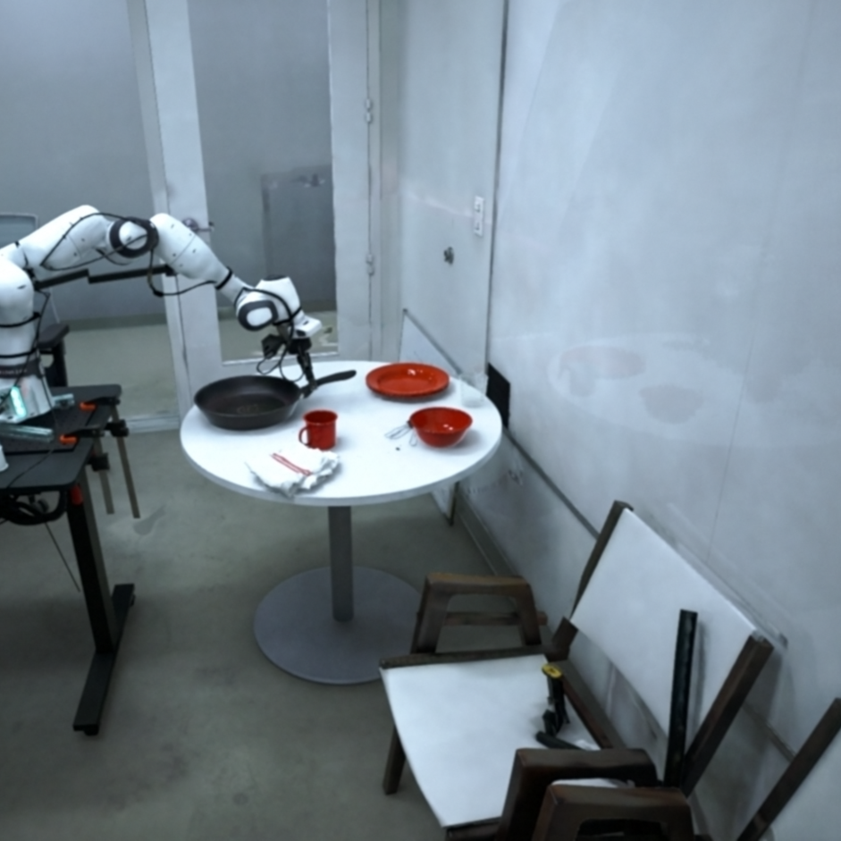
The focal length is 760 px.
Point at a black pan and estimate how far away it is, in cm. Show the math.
Pixel: (255, 409)
Edge pixels: (194, 402), (297, 402)
Size in the image = 297 - 194 = 103 px
Real size ≈ 30.0 cm
Depth = focal length * real size / size in the image = 760 * 30.0 / 103 = 221.4 cm
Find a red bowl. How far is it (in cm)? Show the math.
Pixel: (429, 419)
Edge pixels: (412, 427), (469, 427)
Size in the image = 469 - 412 = 57 px
Real size ≈ 14.4 cm
Depth = focal length * real size / size in the image = 760 * 14.4 / 57 = 192.0 cm
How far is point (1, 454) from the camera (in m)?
1.799
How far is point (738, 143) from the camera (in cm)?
127.5
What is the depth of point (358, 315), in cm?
382.8
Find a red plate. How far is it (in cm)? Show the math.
Pixel: (423, 378)
Edge pixels: (365, 379), (449, 379)
Size in the image = 449 - 365 = 84 px
Real size ≈ 25.7 cm
Depth = focal length * real size / size in the image = 760 * 25.7 / 84 = 232.5 cm
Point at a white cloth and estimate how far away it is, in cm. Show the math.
Pixel: (275, 475)
Edge pixels: (261, 479), (328, 457)
Size in the image = sqrt((328 - 261)^2 + (479 - 457)^2) = 71 px
Real size ≈ 17.6 cm
Depth = focal length * real size / size in the image = 760 * 17.6 / 71 = 188.4 cm
